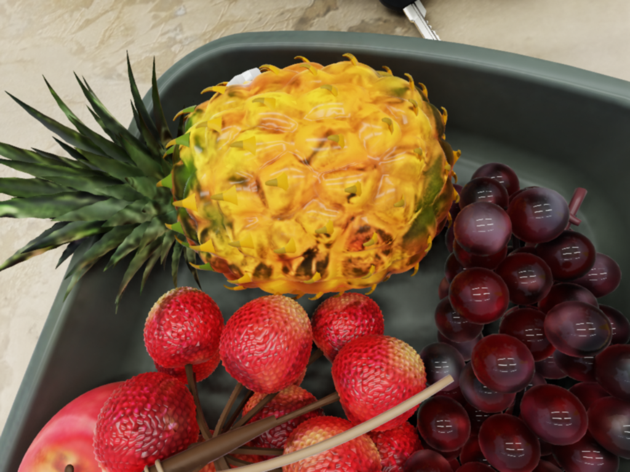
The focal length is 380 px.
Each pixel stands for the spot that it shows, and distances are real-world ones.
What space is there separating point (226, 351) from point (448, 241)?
11.3 cm

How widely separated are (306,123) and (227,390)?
0.524ft

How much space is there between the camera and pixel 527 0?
8.84 inches

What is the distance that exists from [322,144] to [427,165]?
0.128ft

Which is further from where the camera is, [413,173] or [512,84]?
[512,84]

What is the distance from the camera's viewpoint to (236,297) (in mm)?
227

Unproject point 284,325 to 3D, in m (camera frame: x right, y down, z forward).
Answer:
(-0.012, 0.034, 0.146)

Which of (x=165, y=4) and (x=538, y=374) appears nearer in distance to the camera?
(x=538, y=374)

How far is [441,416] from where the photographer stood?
0.487 feet

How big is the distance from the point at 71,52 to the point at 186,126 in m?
0.231

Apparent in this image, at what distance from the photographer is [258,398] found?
167 millimetres

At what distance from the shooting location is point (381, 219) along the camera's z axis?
5.26 inches

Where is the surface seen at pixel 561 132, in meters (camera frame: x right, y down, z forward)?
(0.108, -0.045, 0.168)

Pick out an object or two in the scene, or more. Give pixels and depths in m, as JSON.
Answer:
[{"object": "pineapple", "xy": [288, 195], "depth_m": 0.128}]

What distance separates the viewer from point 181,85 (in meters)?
0.199

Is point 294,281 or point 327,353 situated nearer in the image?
point 294,281

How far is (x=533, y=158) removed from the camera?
19.2 cm

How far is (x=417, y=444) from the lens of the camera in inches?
6.37
